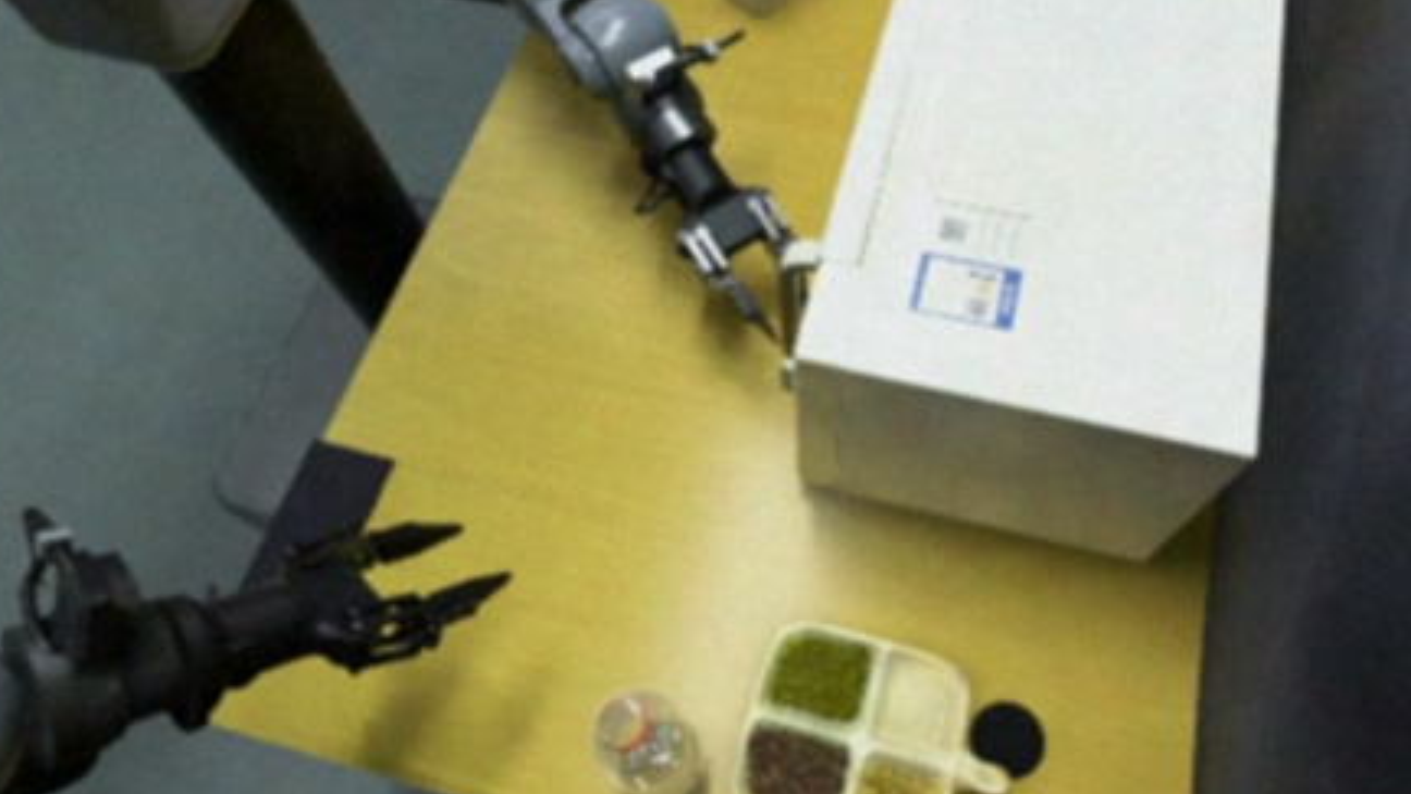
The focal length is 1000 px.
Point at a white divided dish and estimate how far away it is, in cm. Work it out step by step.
Position in the image: (919, 740)
Edges: (748, 715), (1005, 788)
Size in pixels = √((1005 - 748)² + (788 - 715)²) = 267 px
True size ≈ 20.2 cm
Distance from the camera = focal length × true size / size in pixels = 1000 × 20.2 / 267 = 75.7 cm
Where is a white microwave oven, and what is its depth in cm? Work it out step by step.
Position in the image: (1076, 214)
Edges: (833, 205), (1266, 273)
Size in pixels = √((1266 - 833)² + (273 - 205)²) = 438 px
True size ≈ 29.8 cm
Distance from the camera = focal length × true size / size in pixels = 1000 × 29.8 / 438 = 68.0 cm
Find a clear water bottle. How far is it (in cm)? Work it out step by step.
Position in the image: (638, 746)
Edges: (610, 780), (682, 709)
Size in pixels = √((682 - 610)² + (780 - 709)²) = 101 px
True size ≈ 6.2 cm
Distance from the camera = focal length × true size / size in pixels = 1000 × 6.2 / 101 = 61.4 cm
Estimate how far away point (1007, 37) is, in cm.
77.4
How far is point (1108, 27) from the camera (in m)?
0.776
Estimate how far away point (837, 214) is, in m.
0.709
